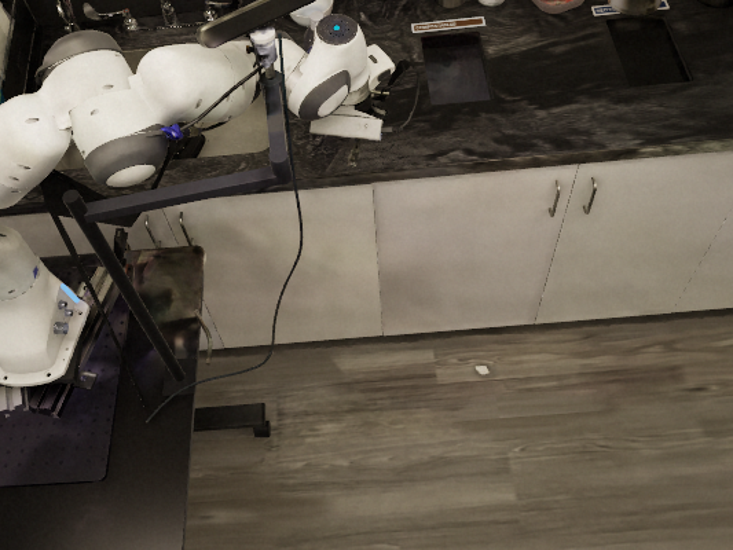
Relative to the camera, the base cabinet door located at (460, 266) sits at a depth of 6 feet.
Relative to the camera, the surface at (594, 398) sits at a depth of 7 feet.
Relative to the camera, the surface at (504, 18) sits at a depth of 6 feet.
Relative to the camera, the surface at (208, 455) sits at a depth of 7 feet.
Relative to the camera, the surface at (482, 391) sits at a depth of 7 feet.
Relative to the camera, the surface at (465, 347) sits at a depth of 8 feet.
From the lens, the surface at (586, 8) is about 6 feet away.
